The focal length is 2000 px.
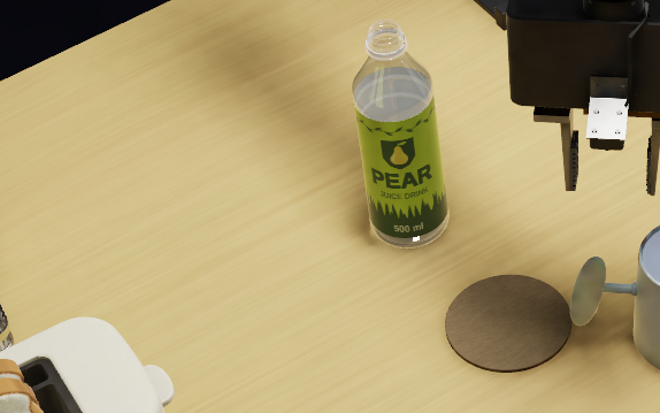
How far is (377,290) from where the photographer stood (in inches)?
65.22

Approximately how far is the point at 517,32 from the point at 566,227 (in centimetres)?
32.4

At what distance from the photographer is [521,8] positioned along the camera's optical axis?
4.598ft

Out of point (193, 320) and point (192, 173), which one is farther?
point (192, 173)

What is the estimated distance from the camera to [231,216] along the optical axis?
1737mm

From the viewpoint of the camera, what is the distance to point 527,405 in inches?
61.18

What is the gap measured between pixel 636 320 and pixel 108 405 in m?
0.43

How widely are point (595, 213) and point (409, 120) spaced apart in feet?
0.68

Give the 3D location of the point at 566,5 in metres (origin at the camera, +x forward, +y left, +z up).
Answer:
(1.401, -0.166, 0.141)

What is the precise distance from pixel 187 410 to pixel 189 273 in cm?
14.9

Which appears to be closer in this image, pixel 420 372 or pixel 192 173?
pixel 420 372

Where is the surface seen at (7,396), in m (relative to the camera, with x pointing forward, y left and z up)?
(1.338, 0.216, -0.127)

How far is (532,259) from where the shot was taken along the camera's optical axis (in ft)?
5.45

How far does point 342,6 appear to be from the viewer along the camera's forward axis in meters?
1.92

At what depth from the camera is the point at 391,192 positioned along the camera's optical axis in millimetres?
1636

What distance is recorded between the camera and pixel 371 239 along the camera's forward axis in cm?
169.8
